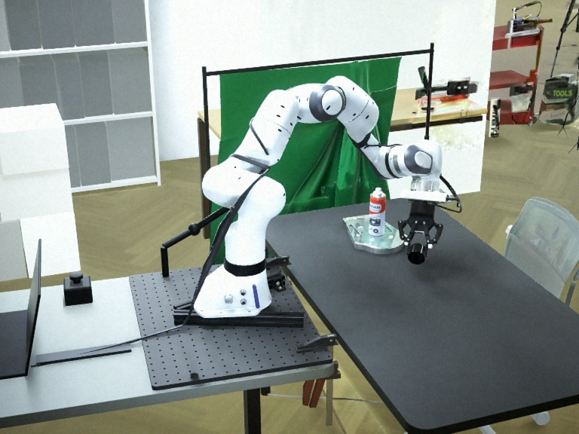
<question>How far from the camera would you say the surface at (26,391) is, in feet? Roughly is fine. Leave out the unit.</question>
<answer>7</answer>
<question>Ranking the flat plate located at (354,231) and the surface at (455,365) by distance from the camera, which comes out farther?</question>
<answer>flat plate located at (354,231)</answer>
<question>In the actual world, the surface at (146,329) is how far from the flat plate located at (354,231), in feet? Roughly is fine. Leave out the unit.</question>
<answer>3</answer>
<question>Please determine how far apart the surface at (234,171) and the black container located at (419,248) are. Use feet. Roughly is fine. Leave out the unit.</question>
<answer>2</answer>
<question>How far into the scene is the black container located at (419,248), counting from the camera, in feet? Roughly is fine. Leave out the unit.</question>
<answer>9</answer>
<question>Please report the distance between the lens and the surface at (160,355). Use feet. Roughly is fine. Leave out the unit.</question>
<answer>8</answer>
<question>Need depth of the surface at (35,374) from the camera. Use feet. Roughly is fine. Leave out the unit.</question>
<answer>7</answer>
